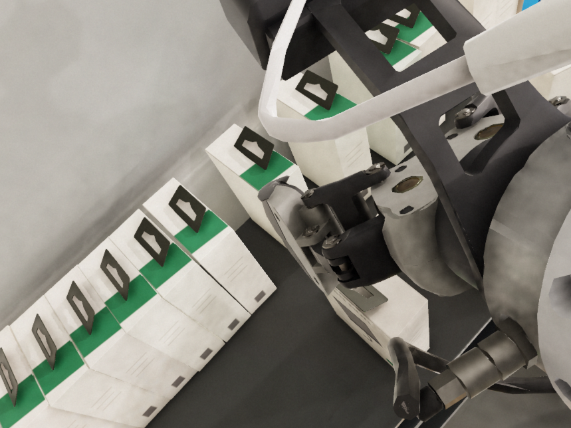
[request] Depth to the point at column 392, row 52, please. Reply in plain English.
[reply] I'd say 489 mm.
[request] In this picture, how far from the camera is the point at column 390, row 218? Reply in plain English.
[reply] Approximately 166 mm.
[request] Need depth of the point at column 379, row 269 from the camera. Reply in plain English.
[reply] That's 182 mm.
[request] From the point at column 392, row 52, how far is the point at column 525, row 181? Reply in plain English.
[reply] Looks like 416 mm.
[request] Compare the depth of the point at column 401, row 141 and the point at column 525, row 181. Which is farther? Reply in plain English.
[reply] The point at column 401, row 141 sits farther back.
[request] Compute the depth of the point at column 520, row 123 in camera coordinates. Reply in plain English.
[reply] 120 mm or so.
